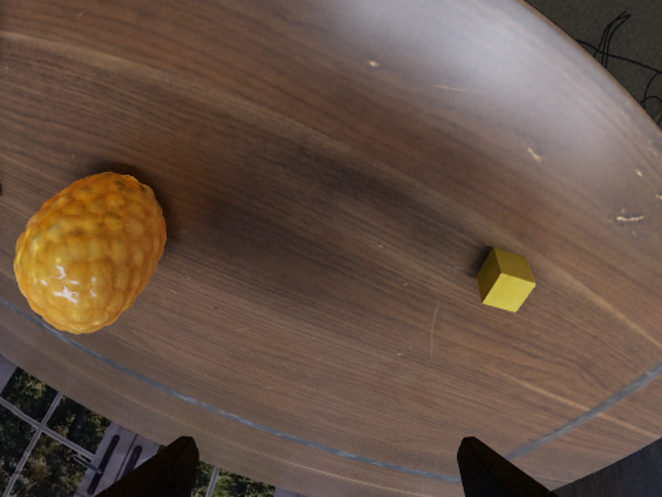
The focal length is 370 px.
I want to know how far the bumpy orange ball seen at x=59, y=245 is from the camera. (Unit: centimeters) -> 14.7
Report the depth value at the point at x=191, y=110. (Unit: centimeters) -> 18.2
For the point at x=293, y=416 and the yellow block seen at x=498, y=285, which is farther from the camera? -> point at x=293, y=416
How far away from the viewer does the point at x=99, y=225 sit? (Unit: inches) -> 6.4
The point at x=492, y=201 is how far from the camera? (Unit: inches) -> 7.4
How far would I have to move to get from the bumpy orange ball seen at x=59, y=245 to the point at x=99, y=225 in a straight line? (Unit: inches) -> 0.9
